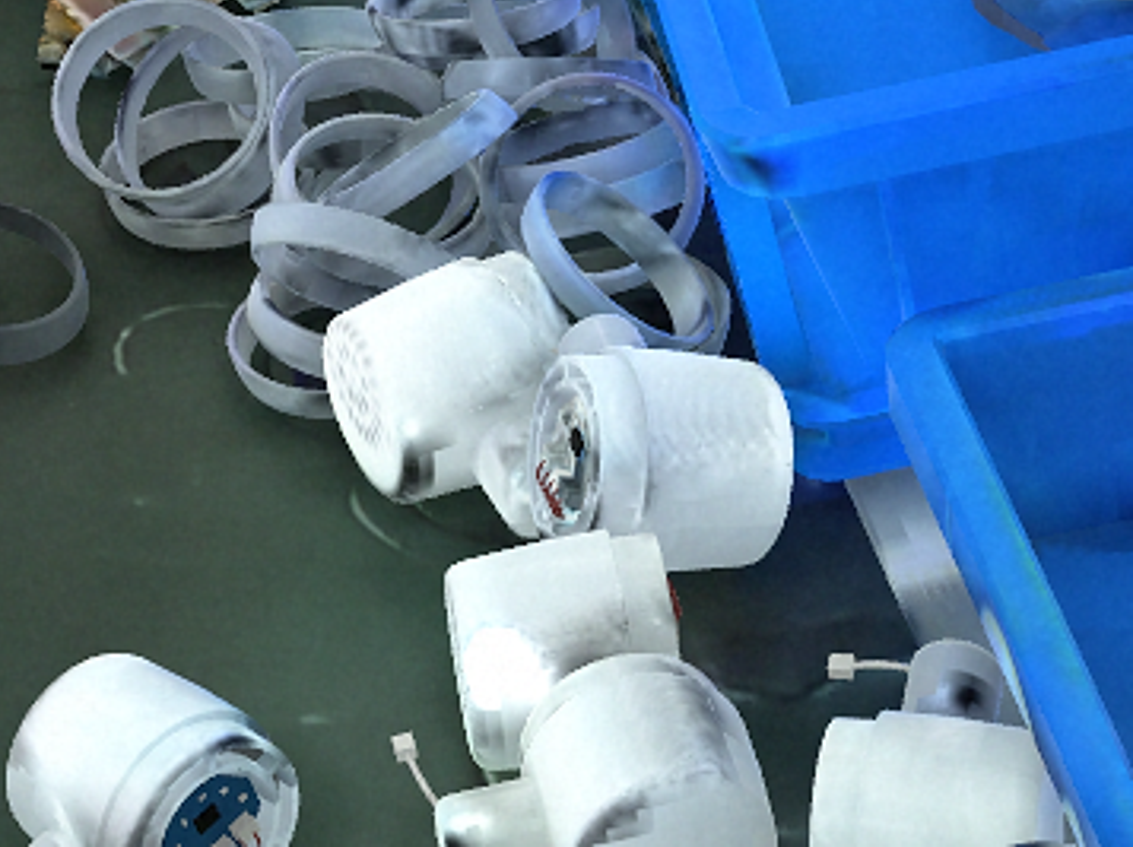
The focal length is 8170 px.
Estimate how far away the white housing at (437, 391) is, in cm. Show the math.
Real size ≈ 6.6 cm
Edges: (421, 501), (458, 260)
Size in pixels = √((458 - 421)² + (501 - 260)²) = 244 px
Depth = focal length × real size / size in pixels = 8170 × 6.6 / 244 = 221.0 cm
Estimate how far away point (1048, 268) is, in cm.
217.5
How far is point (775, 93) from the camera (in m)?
2.17
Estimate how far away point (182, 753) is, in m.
2.06
